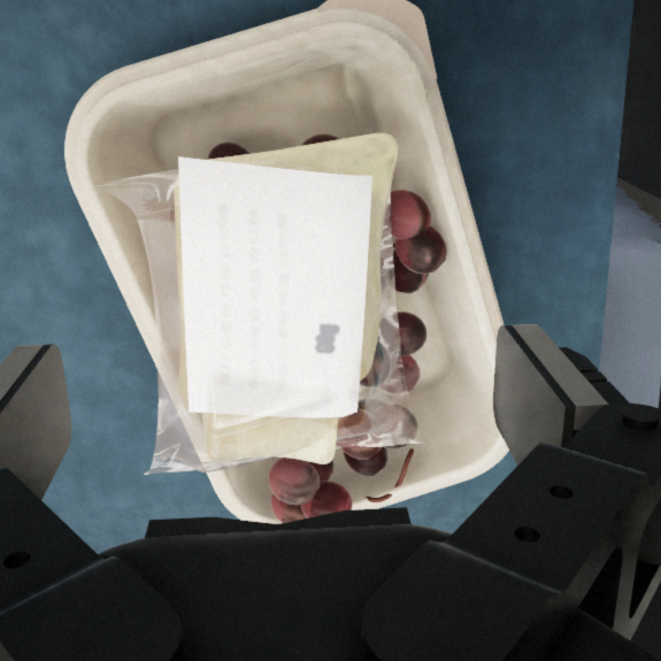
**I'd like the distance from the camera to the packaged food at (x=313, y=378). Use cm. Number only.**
23.4

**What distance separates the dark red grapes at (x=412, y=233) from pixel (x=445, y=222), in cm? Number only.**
1.2

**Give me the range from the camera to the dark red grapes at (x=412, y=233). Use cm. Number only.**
26.1

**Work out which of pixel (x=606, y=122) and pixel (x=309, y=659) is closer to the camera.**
pixel (x=309, y=659)

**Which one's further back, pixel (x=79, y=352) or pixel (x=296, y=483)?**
pixel (x=79, y=352)

